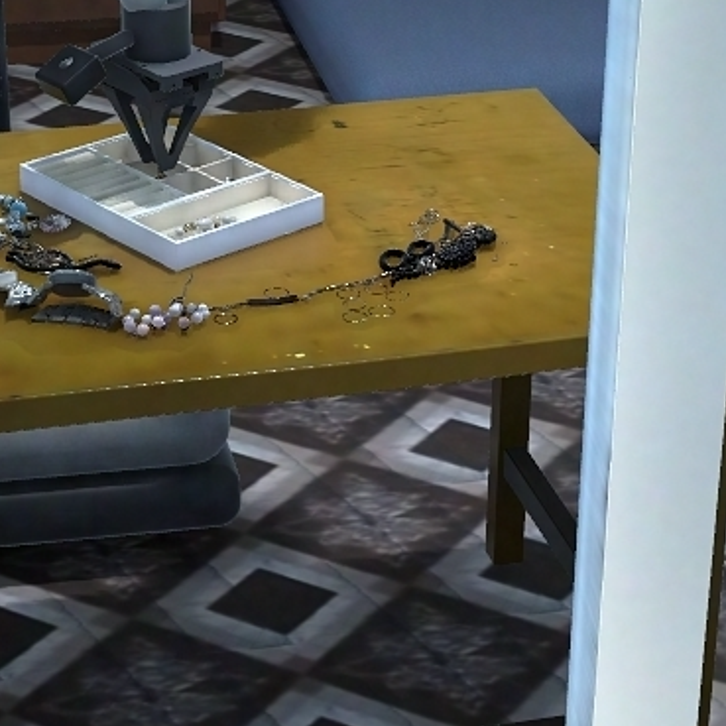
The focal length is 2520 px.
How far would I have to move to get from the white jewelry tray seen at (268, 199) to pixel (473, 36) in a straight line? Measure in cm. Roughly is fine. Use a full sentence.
The white jewelry tray seen at (268, 199) and pixel (473, 36) are 158cm apart.
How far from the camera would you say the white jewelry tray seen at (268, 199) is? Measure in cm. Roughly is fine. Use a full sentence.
The depth of the white jewelry tray seen at (268, 199) is 213cm.
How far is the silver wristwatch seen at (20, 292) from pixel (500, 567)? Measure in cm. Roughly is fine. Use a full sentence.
The segment joining the silver wristwatch seen at (20, 292) and pixel (500, 567) has a length of 81cm.
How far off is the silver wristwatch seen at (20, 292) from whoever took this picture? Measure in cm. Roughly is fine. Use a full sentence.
From the look of it, the silver wristwatch seen at (20, 292) is 192cm from the camera.
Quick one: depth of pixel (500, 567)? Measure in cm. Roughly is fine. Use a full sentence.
Pixel (500, 567) is at a depth of 257cm.
